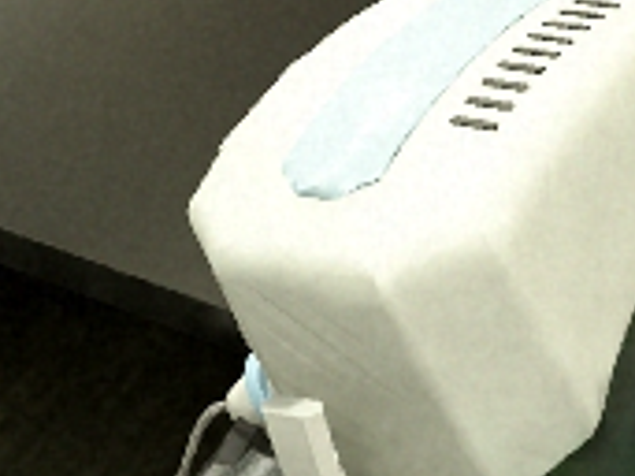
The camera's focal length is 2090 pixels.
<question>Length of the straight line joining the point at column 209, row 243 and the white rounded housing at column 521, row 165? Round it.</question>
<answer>0.08 meters</answer>
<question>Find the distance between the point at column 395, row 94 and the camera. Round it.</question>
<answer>0.52 meters</answer>
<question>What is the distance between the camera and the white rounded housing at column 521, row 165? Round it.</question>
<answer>0.49 meters</answer>
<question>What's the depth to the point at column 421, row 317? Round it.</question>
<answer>0.48 meters</answer>
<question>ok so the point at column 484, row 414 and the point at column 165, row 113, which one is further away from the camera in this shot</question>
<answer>The point at column 165, row 113</answer>
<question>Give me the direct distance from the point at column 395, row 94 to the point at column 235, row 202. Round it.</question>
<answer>0.05 meters</answer>
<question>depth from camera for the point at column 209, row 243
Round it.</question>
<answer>0.51 meters</answer>
